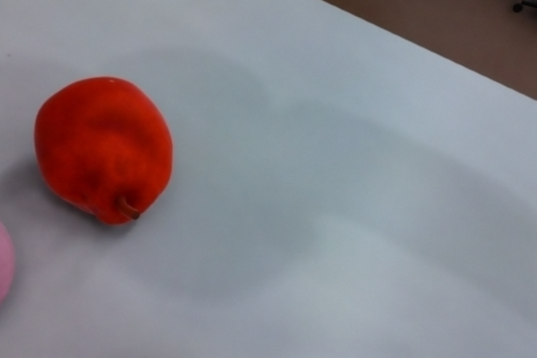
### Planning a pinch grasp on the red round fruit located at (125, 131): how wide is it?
I'd put it at 3.3 inches.

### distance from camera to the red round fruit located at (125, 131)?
About 9.9 inches from the camera.

